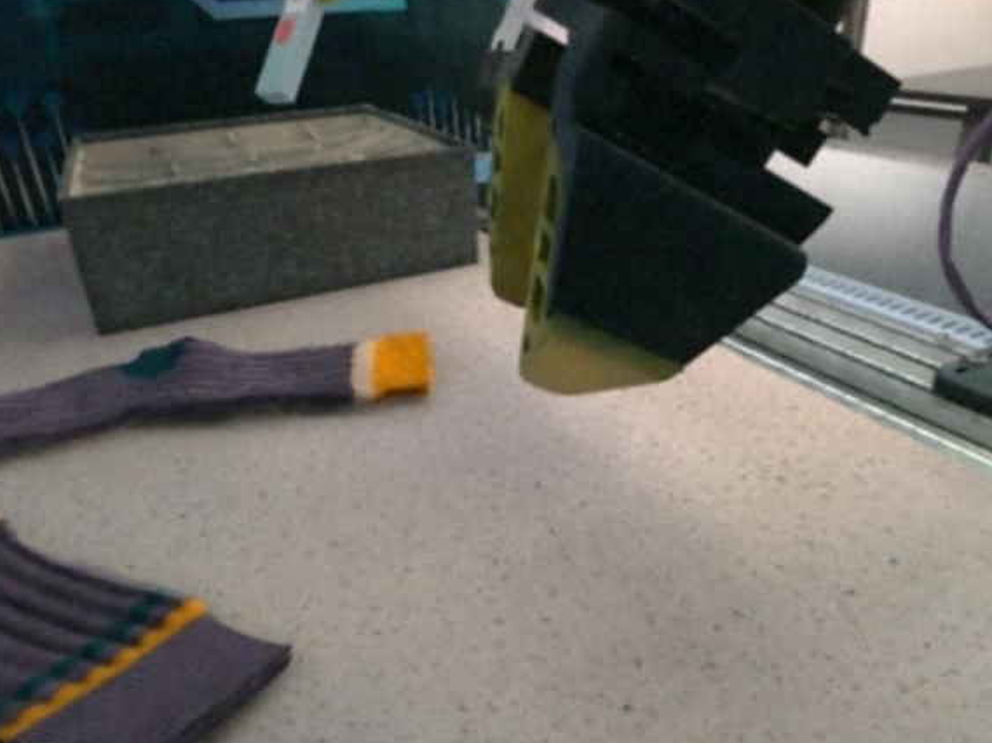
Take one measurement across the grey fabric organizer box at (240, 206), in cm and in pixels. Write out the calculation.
True span ≈ 31.6 cm
Edge pixels: (70, 239), (475, 163)
Span in pixels = √((475 - 70)² + (239 - 163)²) = 412 px
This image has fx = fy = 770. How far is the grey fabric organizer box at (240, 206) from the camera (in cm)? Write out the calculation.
Depth = focal length × true span / span in pixels = 770 × 31.6 / 412 = 59.1 cm
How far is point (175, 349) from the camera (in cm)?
50.7
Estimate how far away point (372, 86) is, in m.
1.031
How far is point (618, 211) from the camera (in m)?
0.152
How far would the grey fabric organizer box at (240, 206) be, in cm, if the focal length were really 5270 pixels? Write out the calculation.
Depth = focal length × true span / span in pixels = 5270 × 31.6 / 412 = 404.2 cm
